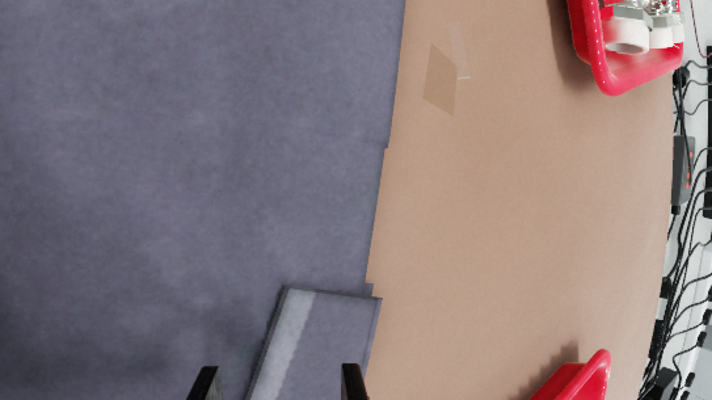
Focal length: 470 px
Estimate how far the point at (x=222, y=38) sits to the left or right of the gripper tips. 0.022 metres left.
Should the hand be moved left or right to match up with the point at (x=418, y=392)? Right.
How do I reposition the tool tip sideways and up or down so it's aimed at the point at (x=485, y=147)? 0.114 metres right, 0.089 metres up.
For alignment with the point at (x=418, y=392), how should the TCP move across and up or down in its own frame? 0.078 metres right, 0.061 metres down.
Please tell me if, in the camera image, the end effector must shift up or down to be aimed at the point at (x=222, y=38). Up.
